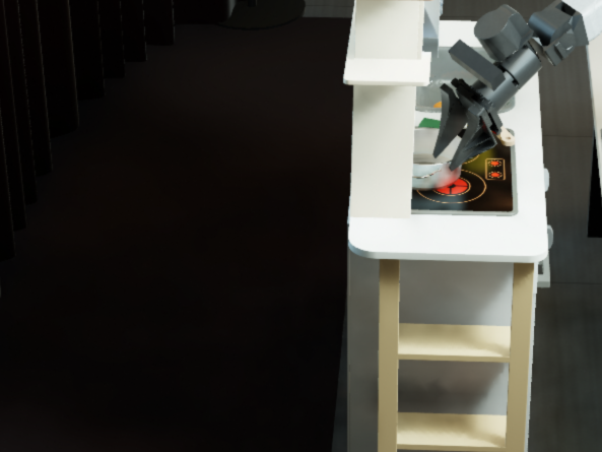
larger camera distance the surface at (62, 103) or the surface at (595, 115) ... the surface at (62, 103)
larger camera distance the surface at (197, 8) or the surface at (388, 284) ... the surface at (197, 8)
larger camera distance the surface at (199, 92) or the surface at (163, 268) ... the surface at (199, 92)
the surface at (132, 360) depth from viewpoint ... 3.84 m
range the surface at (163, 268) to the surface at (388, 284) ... 1.05 m
